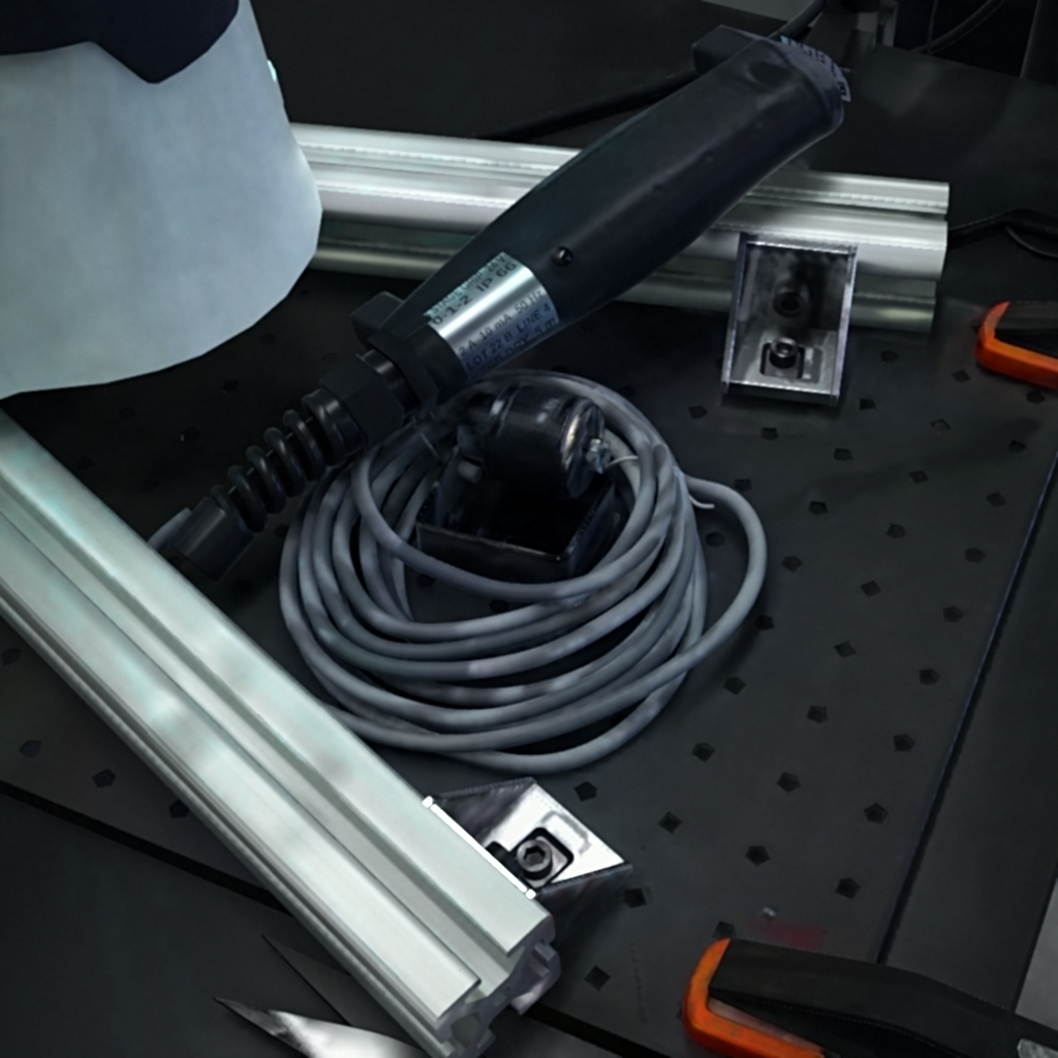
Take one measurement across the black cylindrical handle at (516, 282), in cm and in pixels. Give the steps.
Real span ≈ 26.6 cm
Edge pixels: (175, 552), (813, 48)
Span in the image = √((813 − 175)² + (552 − 48)²) = 813 px
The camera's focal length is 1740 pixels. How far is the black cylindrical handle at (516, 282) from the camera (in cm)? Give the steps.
Depth = focal length × real span / span in the image = 1740 × 26.6 / 813 = 56.9 cm
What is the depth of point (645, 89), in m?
0.71
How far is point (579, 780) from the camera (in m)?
0.49
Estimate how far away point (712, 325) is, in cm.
61.4
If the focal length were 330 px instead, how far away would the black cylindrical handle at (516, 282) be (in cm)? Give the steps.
Depth = focal length × real span / span in the image = 330 × 26.6 / 813 = 10.8 cm
